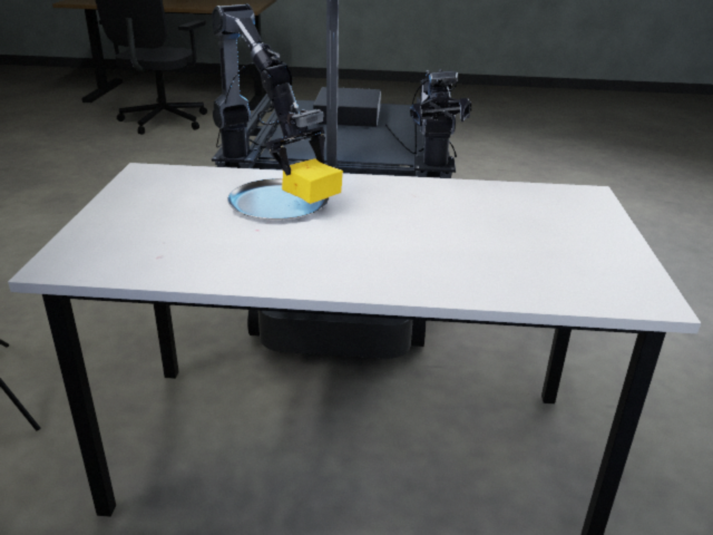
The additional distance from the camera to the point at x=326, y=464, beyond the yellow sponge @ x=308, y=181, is 34 centimeters.
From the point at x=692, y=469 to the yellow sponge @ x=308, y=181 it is 142 centimeters.
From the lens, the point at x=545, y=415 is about 215 centimeters away.
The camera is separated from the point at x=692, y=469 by 196 centimeters.
